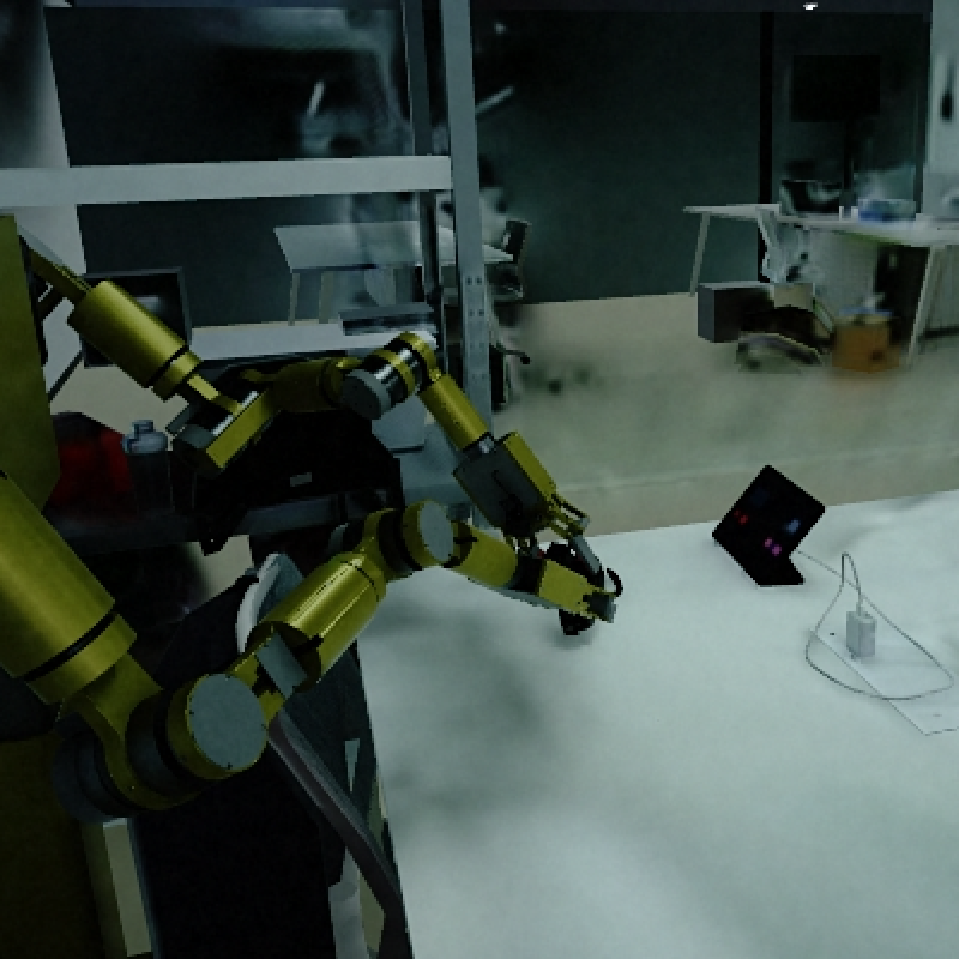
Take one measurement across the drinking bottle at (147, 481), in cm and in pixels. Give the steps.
True size ~ 18.8 cm
Endpoints: (142, 419), (151, 517)
Apparent size = sqrt((151 - 142)**2 + (517 - 419)**2) = 98 px
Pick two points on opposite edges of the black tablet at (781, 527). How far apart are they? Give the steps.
True size ~ 14.9 cm
Endpoints: (745, 572), (808, 494)
Apparent size = sqrt((808 - 745)**2 + (572 - 494)**2) = 100 px
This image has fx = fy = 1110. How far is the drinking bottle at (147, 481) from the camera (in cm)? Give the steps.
Distance from the camera = focal length * true size / apparent size = 1110 * 18.8 / 98 = 212.9 cm
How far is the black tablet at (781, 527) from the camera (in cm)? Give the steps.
Distance from the camera = focal length * true size / apparent size = 1110 * 14.9 / 100 = 165.4 cm
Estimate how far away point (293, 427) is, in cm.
212.1
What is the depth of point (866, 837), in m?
1.04
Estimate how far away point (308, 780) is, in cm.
104.4
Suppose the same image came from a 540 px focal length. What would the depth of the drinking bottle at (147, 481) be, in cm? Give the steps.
Distance from the camera = focal length * true size / apparent size = 540 * 18.8 / 98 = 103.6 cm
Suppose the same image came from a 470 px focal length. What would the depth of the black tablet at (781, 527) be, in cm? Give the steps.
Distance from the camera = focal length * true size / apparent size = 470 * 14.9 / 100 = 70.0 cm
